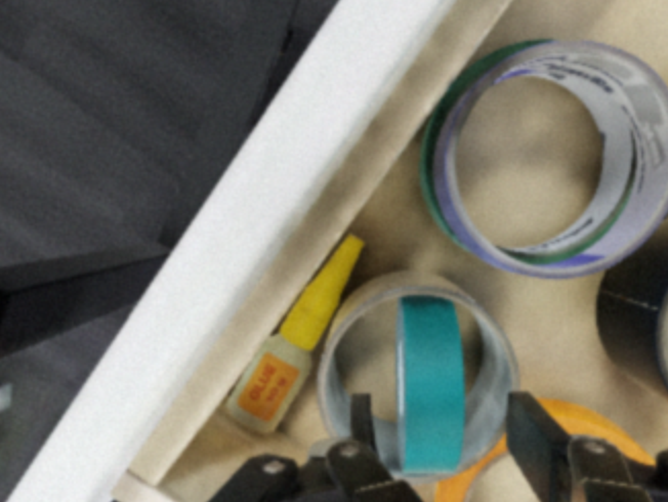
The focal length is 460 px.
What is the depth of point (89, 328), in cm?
98.8
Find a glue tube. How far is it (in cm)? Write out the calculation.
Location: (257, 404)
Endpoints: (245, 423), (294, 344)
Apparent span = √((294 − 245)² + (423 − 344)²) = 93 px
Physical span ≈ 4.6 cm
Depth = focal length × physical span / apparent span = 460 × 4.6 / 93 = 22.8 cm
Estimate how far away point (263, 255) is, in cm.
11.9
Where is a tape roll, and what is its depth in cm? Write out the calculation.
Location: (658, 179)
Endpoints: (558, 41), (558, 278)
Apparent span = 278 − 41 = 237 px
Physical span ≈ 8.3 cm
Depth = focal length × physical span / apparent span = 460 × 8.3 / 237 = 16.1 cm
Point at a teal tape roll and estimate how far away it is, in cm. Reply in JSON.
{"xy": [441, 363], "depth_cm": 15.8}
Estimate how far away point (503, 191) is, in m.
0.215
